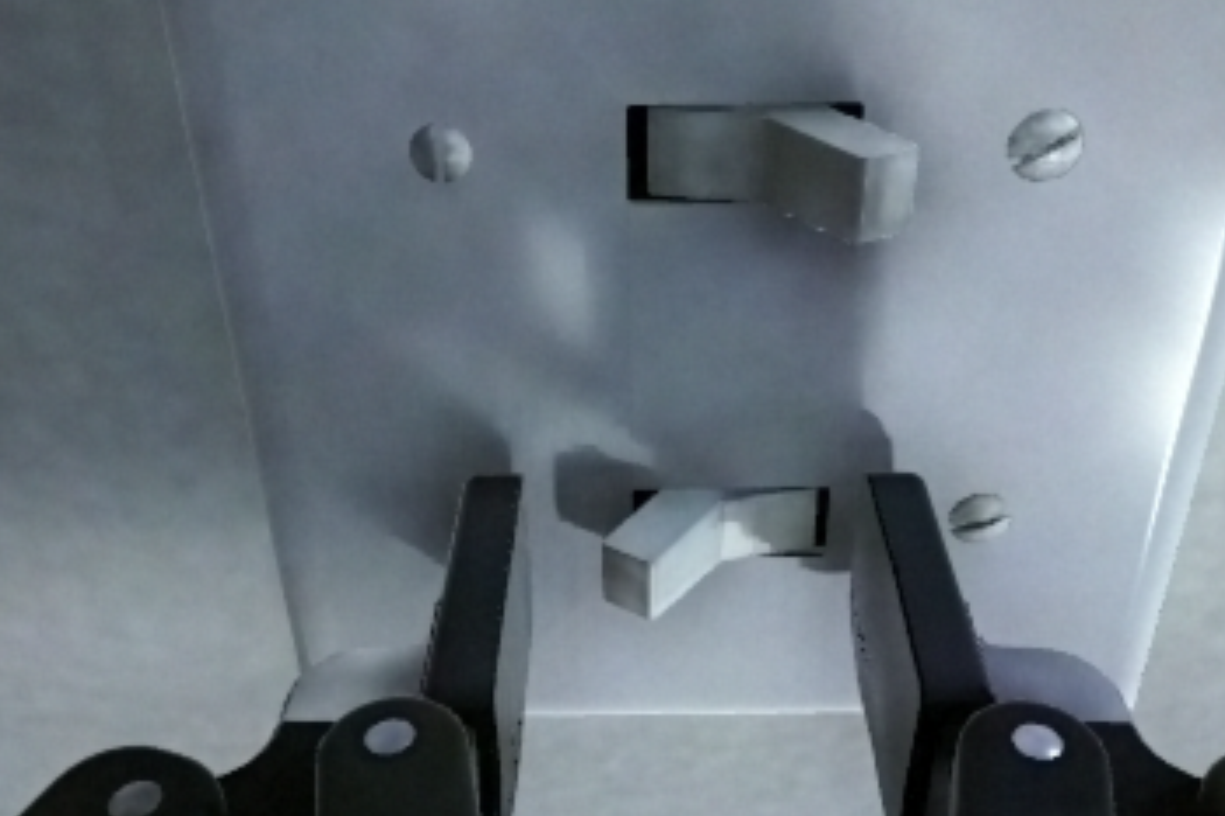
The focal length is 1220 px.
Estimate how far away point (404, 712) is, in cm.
10.1
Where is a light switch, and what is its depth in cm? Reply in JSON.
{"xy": [796, 173], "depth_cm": 11.7}
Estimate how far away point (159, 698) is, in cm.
16.8
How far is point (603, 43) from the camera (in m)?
0.116
